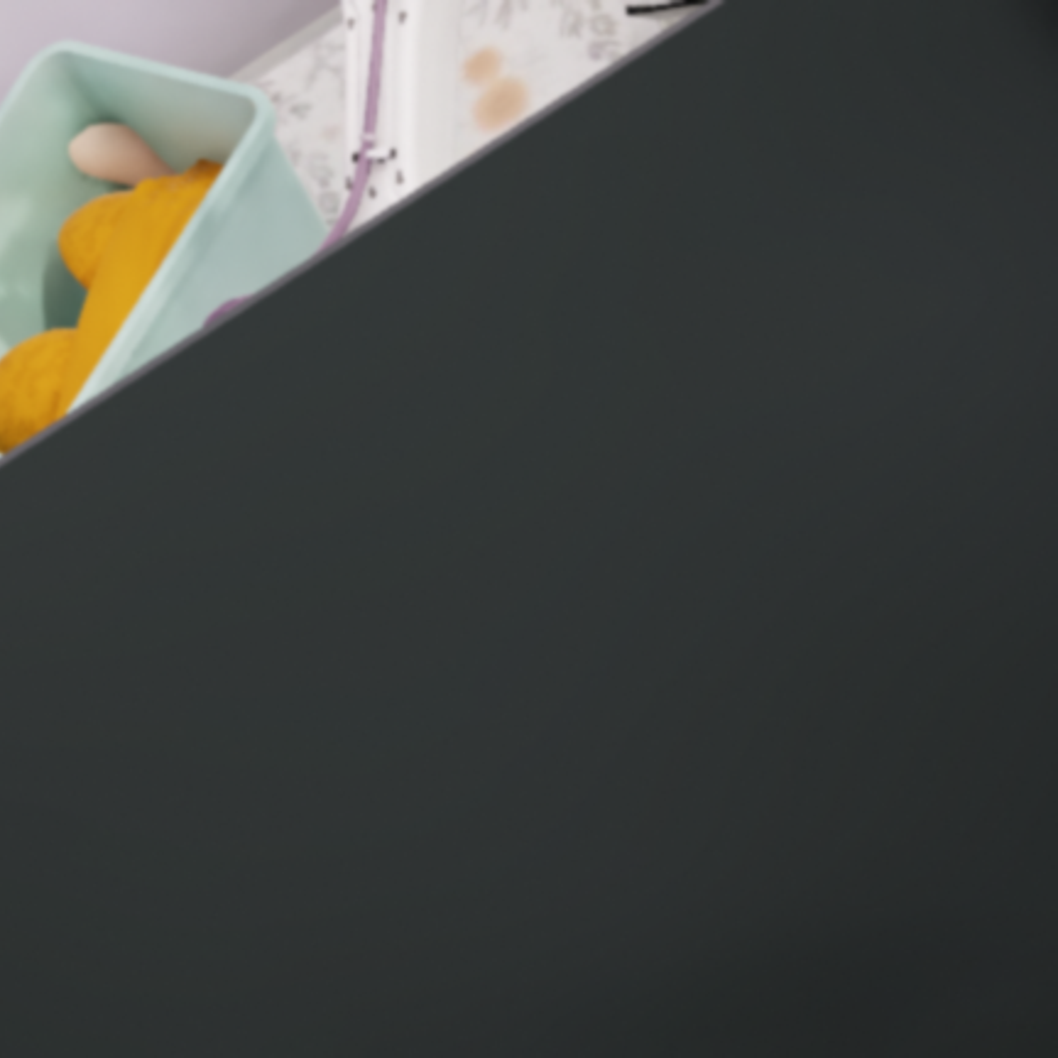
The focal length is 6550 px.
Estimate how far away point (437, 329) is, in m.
2.757
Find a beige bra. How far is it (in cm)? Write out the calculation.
Location: (106, 148)
Endpoints: (71, 141), (168, 165)
Span in the image = sqrt((168 - 71)^2 + (165 - 141)^2) = 100 px
True span ≈ 6.5 cm
Distance from the camera = focal length * true span / span in the image = 6550 * 6.5 / 100 = 425.8 cm
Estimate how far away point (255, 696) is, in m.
2.880
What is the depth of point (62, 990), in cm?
297.8
